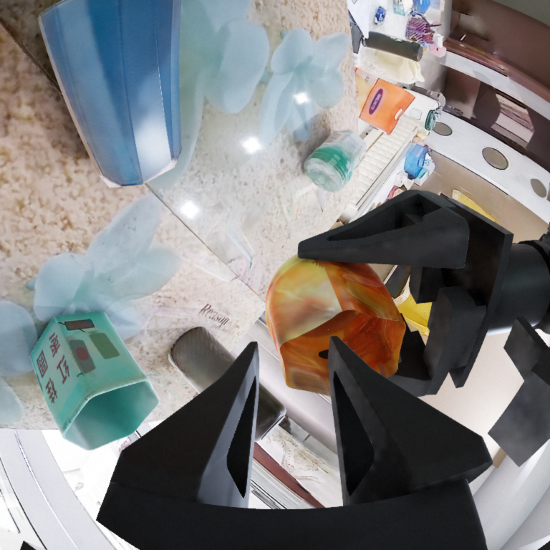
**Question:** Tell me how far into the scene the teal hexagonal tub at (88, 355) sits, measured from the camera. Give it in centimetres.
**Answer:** 17.8 centimetres

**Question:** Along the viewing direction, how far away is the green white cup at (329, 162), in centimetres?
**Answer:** 32.5 centimetres

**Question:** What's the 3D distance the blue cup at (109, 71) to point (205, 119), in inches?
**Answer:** 5.3 inches

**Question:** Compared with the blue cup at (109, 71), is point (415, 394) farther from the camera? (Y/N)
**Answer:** Y

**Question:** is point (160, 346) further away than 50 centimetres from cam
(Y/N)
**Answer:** N

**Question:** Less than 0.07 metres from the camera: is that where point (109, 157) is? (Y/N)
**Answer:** N

